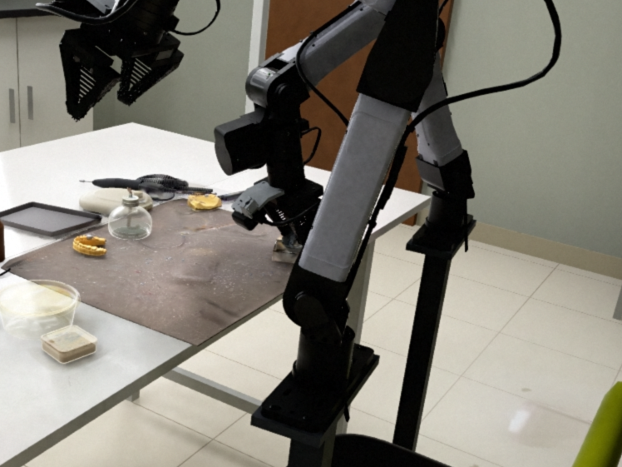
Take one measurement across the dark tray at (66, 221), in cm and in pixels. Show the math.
Real span ~ 15.1 cm
Edges: (1, 211), (84, 227)
Span in the image = sqrt((84 - 1)**2 + (227 - 211)**2) = 85 px
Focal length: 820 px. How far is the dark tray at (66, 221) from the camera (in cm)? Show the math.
Distance = focal length * real span / span in the image = 820 * 15.1 / 85 = 145.7 cm
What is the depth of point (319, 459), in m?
0.96
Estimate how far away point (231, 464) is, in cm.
208.5
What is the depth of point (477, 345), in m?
2.81
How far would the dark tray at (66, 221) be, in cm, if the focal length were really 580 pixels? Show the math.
Distance = focal length * real span / span in the image = 580 * 15.1 / 85 = 103.0 cm
